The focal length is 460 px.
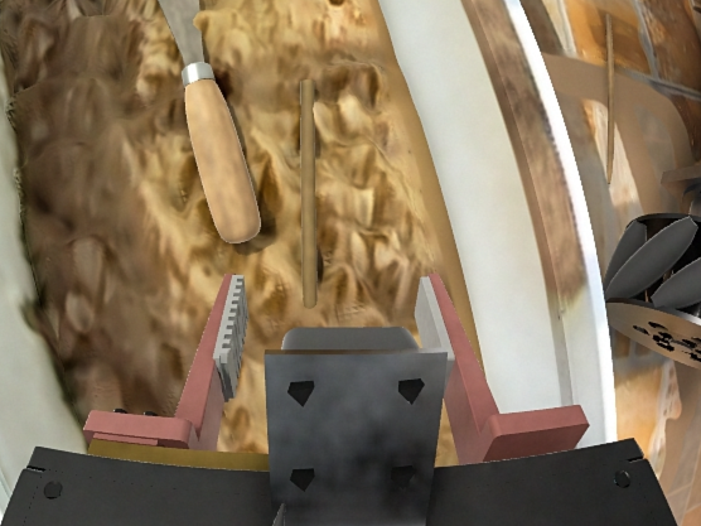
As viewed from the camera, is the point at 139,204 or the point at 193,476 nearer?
the point at 193,476

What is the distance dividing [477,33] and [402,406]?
134 mm

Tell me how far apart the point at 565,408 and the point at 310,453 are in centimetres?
6.8

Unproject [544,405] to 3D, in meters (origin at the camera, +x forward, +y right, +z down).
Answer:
(0.172, 0.081, 0.059)

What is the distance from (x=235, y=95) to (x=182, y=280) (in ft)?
0.297

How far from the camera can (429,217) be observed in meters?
0.217

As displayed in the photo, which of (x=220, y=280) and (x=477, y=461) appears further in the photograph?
(x=220, y=280)

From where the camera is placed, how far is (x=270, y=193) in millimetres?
204

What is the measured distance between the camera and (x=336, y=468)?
69 millimetres

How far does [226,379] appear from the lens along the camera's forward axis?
0.419ft

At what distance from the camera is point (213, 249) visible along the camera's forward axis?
0.661ft

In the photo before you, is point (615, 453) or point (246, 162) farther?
point (246, 162)

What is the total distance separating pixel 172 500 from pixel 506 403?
174 mm

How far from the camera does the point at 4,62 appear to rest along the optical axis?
17.9 centimetres

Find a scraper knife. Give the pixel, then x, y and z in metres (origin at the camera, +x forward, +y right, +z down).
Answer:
(235,210), at (0.186, -0.048, -0.022)

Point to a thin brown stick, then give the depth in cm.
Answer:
(305, 117), 20.4 cm

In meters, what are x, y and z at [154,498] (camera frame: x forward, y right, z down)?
(0.074, -0.037, 0.046)

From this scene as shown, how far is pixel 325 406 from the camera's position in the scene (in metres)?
0.066

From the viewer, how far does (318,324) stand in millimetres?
204
